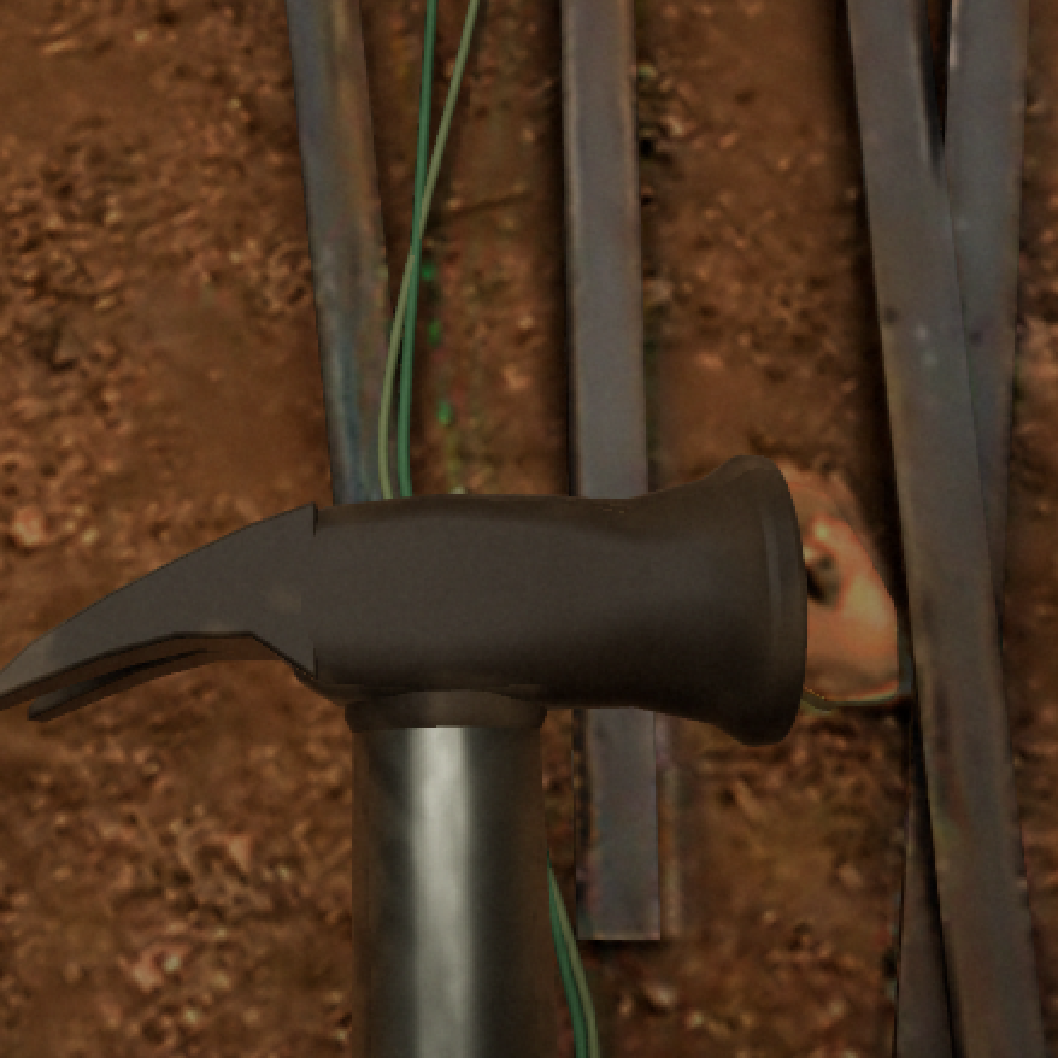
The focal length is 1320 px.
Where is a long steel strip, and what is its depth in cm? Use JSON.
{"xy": [328, 104], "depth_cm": 32.6}
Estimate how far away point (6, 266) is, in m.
0.334
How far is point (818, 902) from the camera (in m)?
0.297
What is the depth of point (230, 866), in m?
0.306
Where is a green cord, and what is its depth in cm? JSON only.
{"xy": [422, 181], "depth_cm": 32.2}
